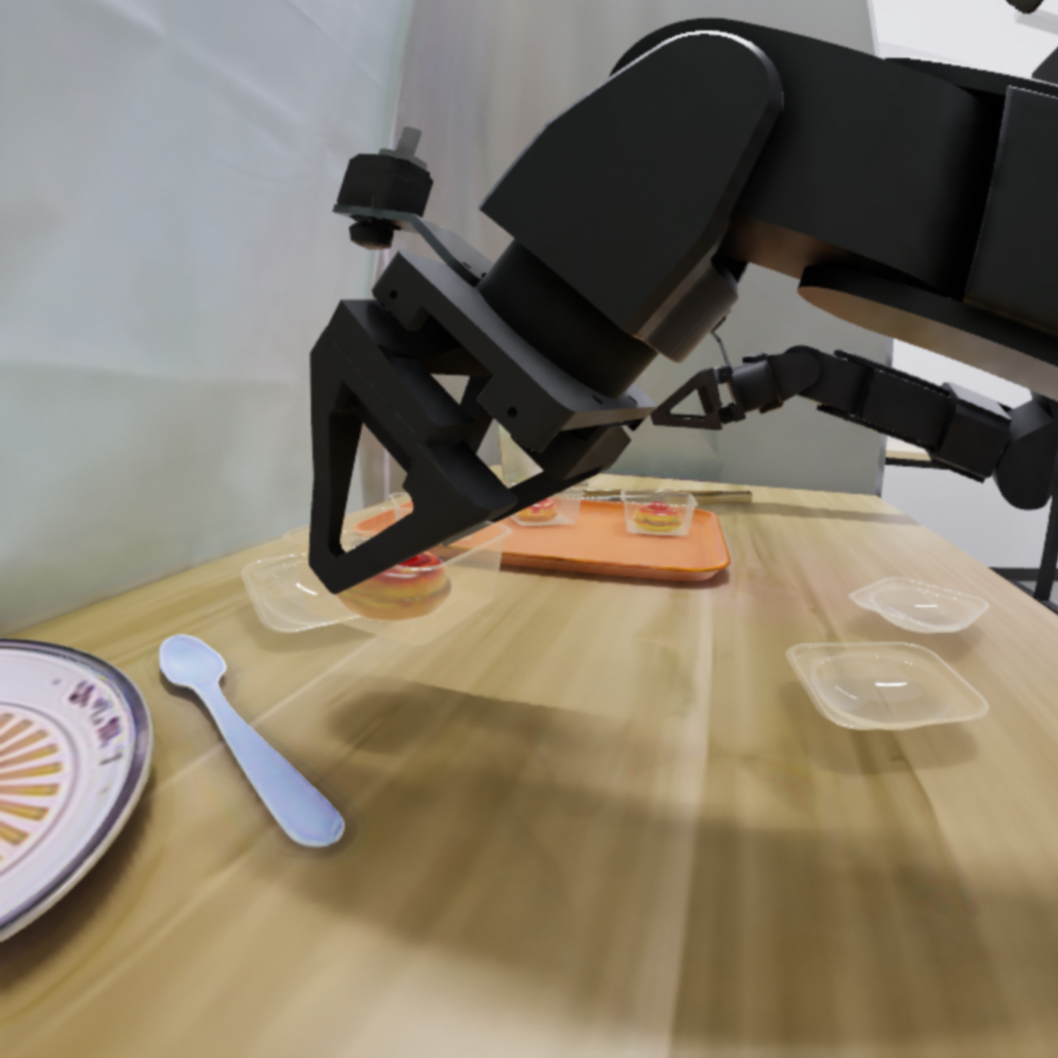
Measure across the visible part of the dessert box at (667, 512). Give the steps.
Physical span ≈ 5.9 cm
Edge pixels: (625, 510), (692, 514)
Span in the image = √((692 - 625)² + (514 - 510)²) = 67 px
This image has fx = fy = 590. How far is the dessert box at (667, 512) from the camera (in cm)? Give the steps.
Distance = focal length × physical span / span in the image = 590 × 5.9 / 67 = 52.0 cm
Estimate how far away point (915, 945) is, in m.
0.10
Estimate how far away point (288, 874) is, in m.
0.12
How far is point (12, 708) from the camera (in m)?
0.14
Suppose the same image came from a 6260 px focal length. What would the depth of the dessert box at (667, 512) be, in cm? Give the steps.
Distance = focal length × physical span / span in the image = 6260 × 5.9 / 67 = 551.3 cm
